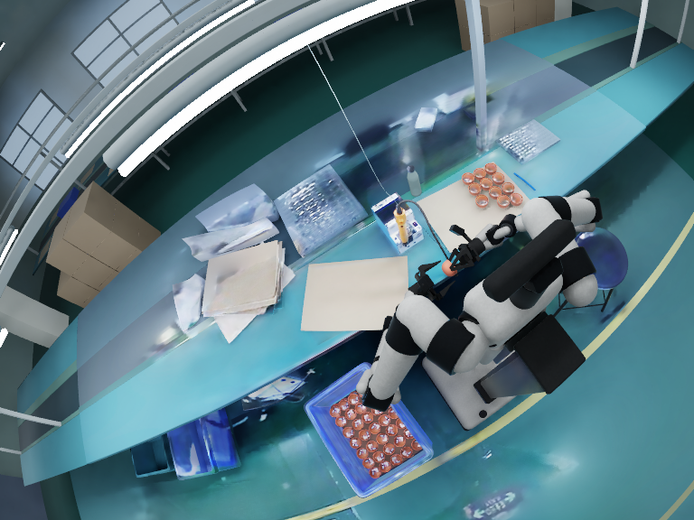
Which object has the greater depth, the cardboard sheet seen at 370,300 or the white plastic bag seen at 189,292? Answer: The more distant is the white plastic bag.
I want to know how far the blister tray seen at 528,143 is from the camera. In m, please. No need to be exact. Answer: Estimated at 1.2 m.
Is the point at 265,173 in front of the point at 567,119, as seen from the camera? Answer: No.
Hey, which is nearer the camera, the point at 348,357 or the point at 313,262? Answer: I'd say the point at 313,262.
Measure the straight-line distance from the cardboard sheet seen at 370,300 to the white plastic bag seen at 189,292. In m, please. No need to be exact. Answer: 1.0 m
